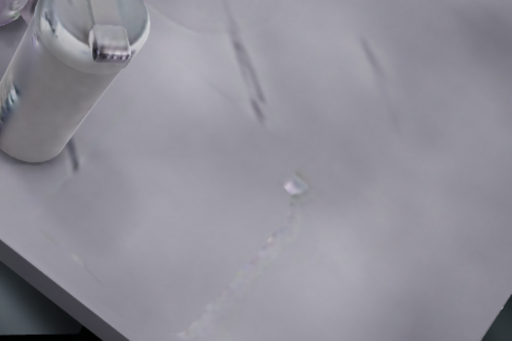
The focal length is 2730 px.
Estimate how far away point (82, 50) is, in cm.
194.0
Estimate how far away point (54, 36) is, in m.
1.945
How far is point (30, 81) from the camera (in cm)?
199.3
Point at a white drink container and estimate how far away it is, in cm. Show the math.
Pixel: (35, 123)
Opposite edges: (4, 74), (82, 122)
Apparent size = √((82 − 4)² + (122 − 74)²) = 92 px
Physical size ≈ 6.8 cm
Depth = focal length × physical size ÷ apparent size = 2730 × 6.8 ÷ 92 = 201.8 cm
